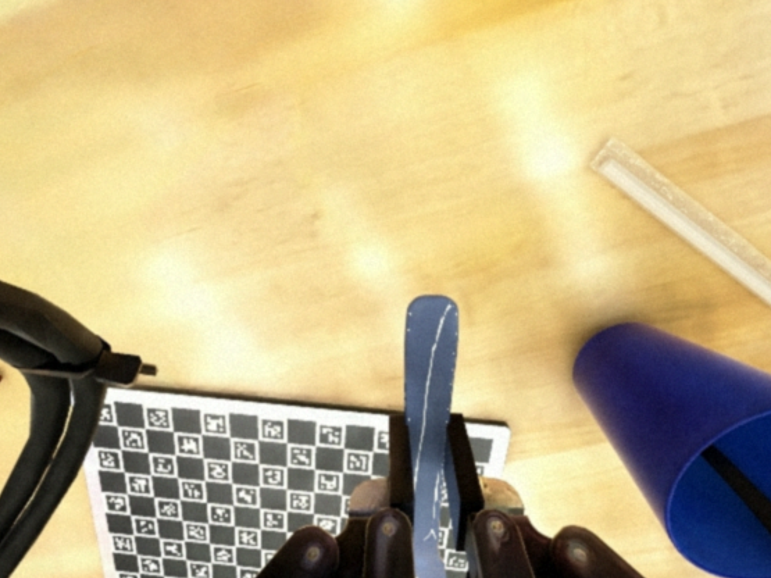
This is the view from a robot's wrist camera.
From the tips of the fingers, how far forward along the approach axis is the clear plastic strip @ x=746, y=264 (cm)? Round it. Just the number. 8
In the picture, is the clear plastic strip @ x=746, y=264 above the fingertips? yes
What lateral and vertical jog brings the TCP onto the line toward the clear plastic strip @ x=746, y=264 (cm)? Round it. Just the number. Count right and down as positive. 19, -5
